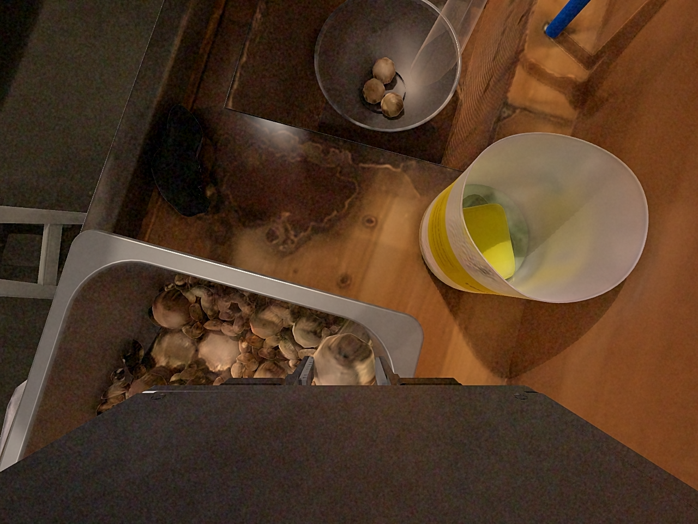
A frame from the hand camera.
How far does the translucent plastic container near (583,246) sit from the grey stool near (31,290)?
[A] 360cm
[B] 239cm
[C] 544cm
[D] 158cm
D
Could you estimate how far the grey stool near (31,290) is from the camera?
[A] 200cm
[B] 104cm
B
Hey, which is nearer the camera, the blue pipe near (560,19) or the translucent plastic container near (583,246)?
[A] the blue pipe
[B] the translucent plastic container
B
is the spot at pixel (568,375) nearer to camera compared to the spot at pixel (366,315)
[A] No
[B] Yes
A
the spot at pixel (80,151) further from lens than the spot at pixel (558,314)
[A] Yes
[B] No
A
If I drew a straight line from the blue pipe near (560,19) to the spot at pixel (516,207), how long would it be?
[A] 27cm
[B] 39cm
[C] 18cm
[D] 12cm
A
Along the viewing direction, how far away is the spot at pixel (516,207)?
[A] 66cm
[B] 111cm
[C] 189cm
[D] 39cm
D
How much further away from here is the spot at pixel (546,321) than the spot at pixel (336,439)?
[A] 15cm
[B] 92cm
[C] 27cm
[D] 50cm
C
